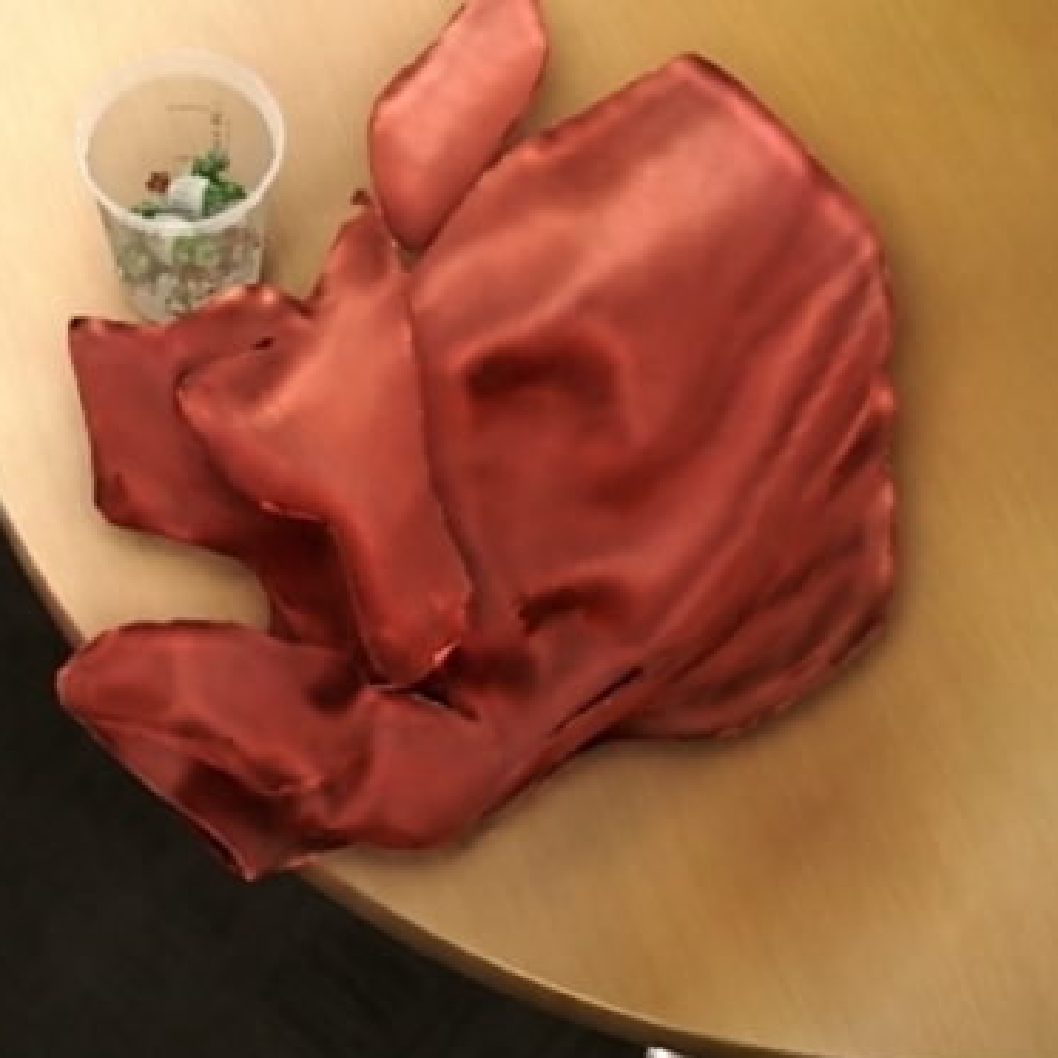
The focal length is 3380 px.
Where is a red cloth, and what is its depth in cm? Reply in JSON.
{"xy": [470, 618], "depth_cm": 143.5}
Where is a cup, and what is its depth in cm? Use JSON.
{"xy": [197, 112], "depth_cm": 153.5}
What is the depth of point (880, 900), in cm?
141.2
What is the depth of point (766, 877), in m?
1.421
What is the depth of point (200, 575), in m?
1.507
